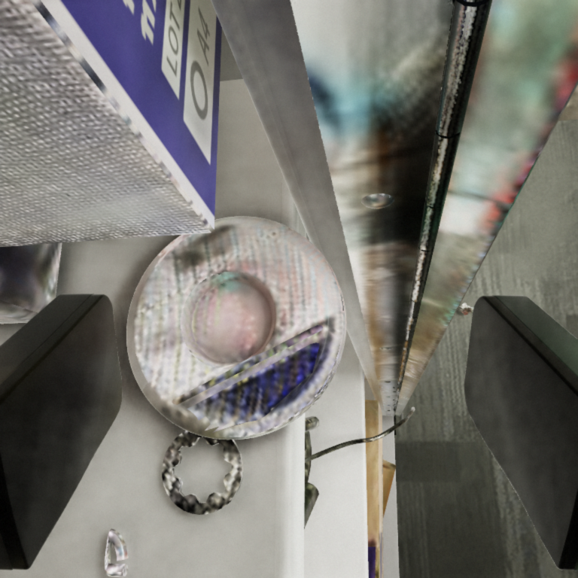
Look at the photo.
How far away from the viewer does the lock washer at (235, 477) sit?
103 millimetres.
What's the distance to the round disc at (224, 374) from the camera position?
99 millimetres.
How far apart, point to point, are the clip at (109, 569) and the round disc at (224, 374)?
44 millimetres.
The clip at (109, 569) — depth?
102 millimetres.
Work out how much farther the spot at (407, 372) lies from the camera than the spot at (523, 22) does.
339 millimetres.
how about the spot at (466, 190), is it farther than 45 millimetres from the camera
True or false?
True.
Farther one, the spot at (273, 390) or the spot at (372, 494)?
The spot at (372, 494).
